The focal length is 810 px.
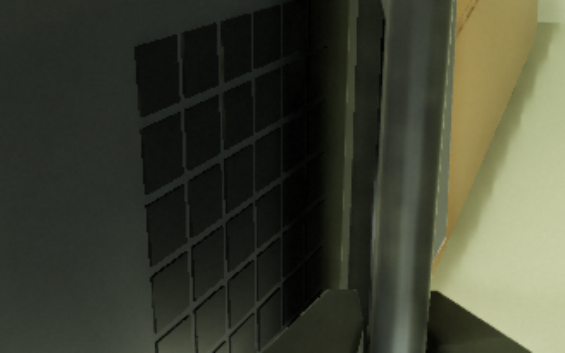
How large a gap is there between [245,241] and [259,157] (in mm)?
26

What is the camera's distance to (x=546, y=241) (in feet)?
5.47

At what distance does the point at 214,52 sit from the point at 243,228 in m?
0.06

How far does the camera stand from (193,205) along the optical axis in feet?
0.69

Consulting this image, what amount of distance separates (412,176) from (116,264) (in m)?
0.12

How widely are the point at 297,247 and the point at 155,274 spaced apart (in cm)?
8.8

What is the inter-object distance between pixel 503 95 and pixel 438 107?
79.17 inches

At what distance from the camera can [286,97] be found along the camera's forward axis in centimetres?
25.3

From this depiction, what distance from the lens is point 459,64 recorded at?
4.986 feet

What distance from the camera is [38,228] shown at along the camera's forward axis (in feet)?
0.52

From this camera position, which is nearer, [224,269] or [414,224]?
[414,224]

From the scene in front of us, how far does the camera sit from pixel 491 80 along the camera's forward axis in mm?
1830

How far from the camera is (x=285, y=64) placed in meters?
0.25

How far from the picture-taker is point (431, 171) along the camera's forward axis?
2.92 inches

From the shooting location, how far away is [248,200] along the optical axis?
9.51 inches

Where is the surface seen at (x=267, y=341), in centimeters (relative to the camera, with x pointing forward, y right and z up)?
(26.9, -0.5, -5.6)

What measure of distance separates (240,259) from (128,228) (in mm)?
60

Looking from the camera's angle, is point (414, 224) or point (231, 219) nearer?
point (414, 224)

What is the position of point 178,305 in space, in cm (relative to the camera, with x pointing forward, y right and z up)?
(21.1, -2.7, -3.4)

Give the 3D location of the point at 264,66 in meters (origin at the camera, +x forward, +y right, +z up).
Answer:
(0.238, -0.005, 0.032)
